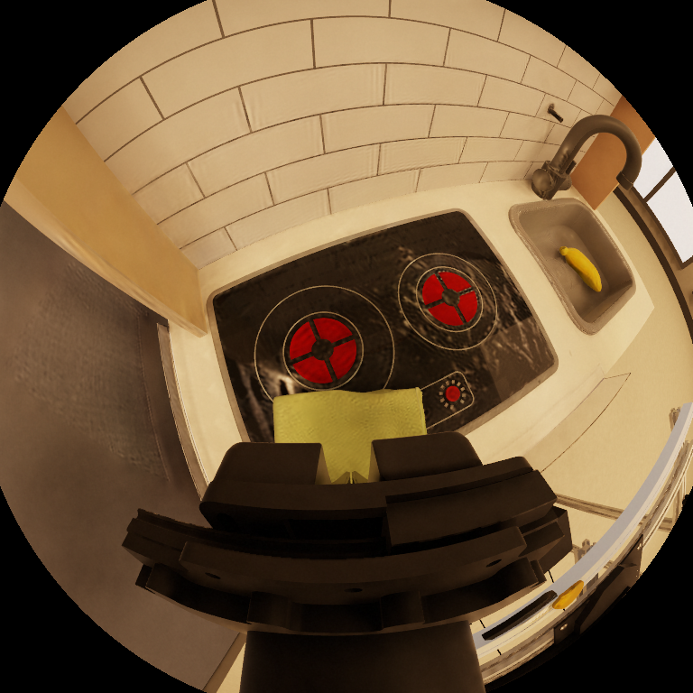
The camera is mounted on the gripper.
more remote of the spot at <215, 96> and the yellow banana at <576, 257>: The yellow banana at <576, 257>.
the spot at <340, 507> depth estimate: 32 millimetres.
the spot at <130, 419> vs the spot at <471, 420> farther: The spot at <130, 419>.
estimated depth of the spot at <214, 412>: 184 millimetres.
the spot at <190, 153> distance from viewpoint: 115 millimetres.
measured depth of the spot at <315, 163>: 169 millimetres.
